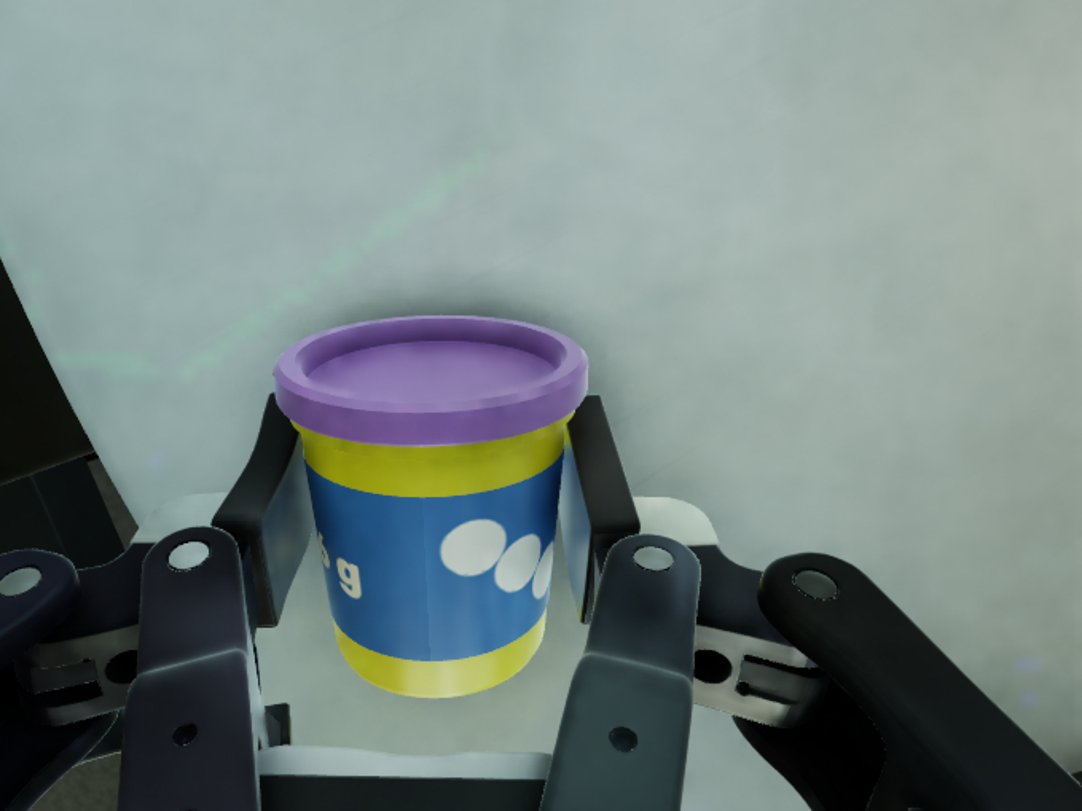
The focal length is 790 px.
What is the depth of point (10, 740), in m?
0.102
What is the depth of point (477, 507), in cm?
11.6
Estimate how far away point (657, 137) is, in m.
0.154
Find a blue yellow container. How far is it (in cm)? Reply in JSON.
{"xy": [407, 598], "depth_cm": 12.0}
